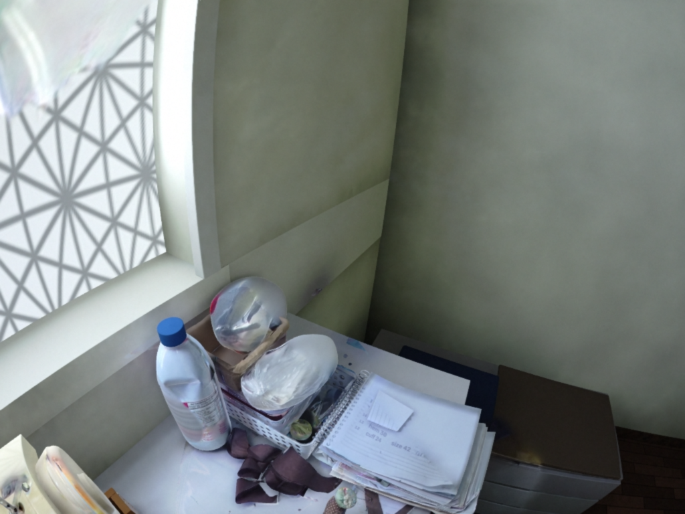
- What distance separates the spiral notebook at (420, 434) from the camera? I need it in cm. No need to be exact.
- That's 43 centimetres.
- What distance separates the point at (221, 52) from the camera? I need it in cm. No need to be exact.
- That's 37 centimetres.
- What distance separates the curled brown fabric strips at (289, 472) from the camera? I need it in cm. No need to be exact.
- That's 38 centimetres.
